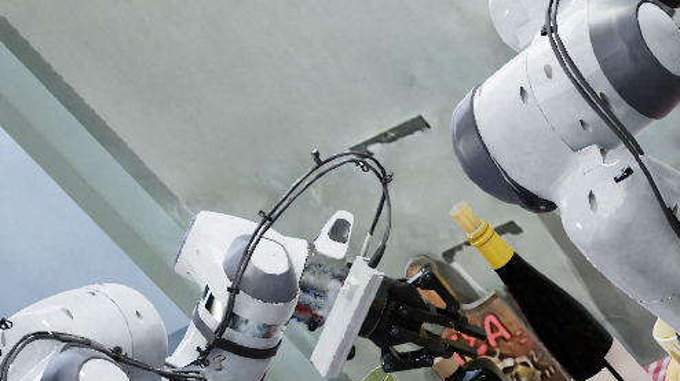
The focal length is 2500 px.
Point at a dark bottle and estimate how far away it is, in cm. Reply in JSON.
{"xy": [544, 315], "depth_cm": 302.1}
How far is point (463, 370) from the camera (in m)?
3.078
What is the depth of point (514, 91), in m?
2.038
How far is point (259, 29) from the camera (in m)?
2.998
